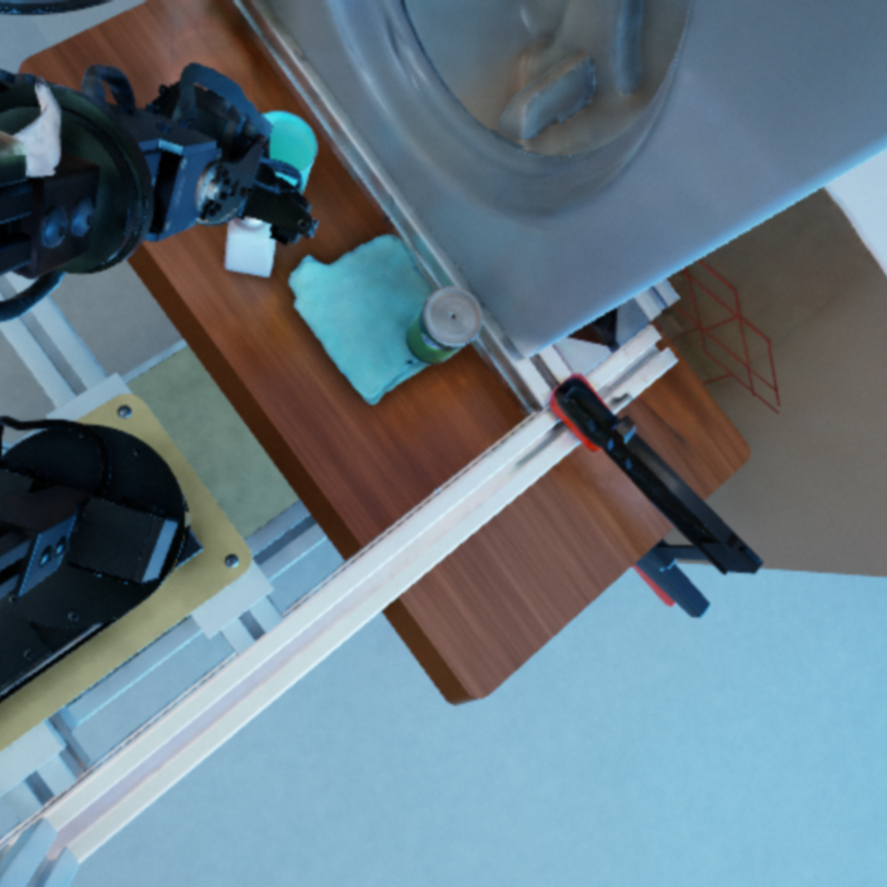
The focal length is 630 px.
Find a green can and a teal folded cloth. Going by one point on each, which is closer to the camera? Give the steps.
Green can: pixel (448, 307), depth ≈ 45.6 cm
Teal folded cloth: pixel (383, 289), depth ≈ 50.9 cm
Depths: 45.6 < 50.9
Closer to the camera: green can
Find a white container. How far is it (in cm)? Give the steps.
Location: (254, 257)
Edges: (225, 246), (273, 251)
Size in the image = √((273 - 225)² + (251 - 246)²) = 48 px
Actual size ≈ 3.4 cm
Depth = focal length × actual size / size in the image = 630 × 3.4 / 48 = 44.6 cm
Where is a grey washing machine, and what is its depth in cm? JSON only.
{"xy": [712, 170], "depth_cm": 27.0}
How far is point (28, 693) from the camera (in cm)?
37.6
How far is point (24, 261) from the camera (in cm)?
14.9
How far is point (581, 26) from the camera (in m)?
0.41
